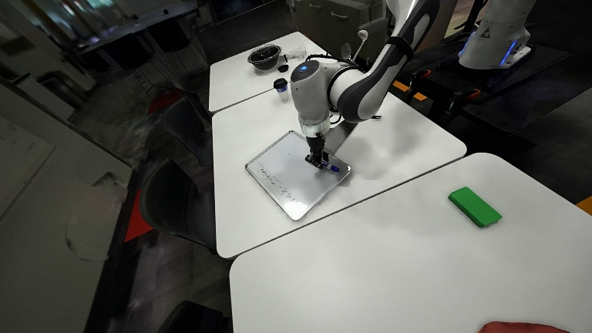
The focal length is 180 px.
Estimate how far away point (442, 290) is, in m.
0.417
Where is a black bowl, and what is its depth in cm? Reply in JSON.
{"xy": [263, 66], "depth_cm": 131.0}
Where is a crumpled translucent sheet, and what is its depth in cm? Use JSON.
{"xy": [296, 52], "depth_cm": 142.2}
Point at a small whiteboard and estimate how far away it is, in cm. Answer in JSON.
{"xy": [278, 170], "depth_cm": 73.4}
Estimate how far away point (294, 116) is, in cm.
94.8
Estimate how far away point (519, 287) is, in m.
0.393
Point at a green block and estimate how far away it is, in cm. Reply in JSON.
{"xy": [478, 208], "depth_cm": 48.4}
